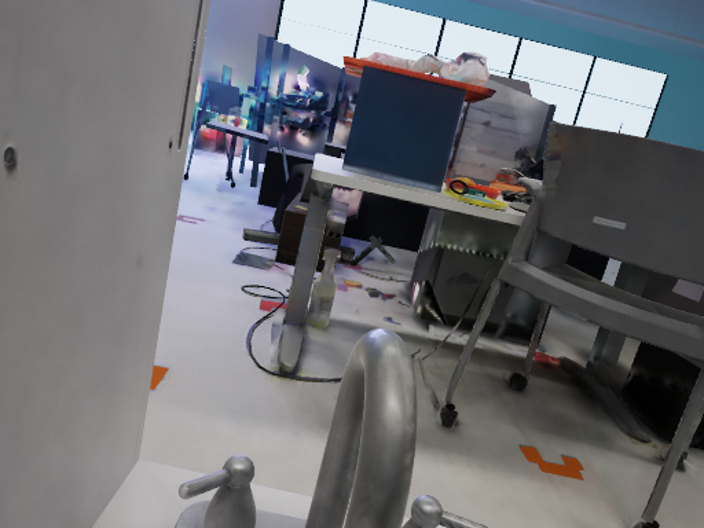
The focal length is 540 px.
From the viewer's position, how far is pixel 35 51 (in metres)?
0.153

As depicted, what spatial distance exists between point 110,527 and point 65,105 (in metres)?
0.238

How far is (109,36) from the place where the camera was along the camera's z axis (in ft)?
0.629

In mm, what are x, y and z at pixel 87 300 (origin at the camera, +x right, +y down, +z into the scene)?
(-111, 15, 224)

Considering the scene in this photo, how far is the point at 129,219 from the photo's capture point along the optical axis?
24.8 cm

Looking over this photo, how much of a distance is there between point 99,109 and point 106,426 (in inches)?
6.69

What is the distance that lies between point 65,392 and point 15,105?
0.411 ft

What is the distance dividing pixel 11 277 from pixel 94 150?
58 millimetres

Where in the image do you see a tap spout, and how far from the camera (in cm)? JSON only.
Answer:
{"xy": [352, 466], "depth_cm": 26.6}

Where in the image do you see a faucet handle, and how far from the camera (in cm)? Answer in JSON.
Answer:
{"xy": [237, 480], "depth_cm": 26.9}

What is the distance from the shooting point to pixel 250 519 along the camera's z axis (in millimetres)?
277

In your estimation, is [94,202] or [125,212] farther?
[125,212]

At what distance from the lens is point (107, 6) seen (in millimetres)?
186

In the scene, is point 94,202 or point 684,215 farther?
point 684,215

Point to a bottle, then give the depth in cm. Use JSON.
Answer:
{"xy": [323, 301], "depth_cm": 184.4}

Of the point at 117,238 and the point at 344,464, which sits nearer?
the point at 117,238

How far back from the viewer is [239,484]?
0.270 m

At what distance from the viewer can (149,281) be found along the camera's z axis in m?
0.294

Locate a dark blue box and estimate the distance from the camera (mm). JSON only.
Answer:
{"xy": [402, 110], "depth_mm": 1378}

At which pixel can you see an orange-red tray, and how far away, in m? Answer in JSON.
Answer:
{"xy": [349, 65], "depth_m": 1.421}

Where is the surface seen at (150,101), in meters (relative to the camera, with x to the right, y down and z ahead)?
(-0.090, -0.073, 0.240)

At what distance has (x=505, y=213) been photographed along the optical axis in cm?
135.5
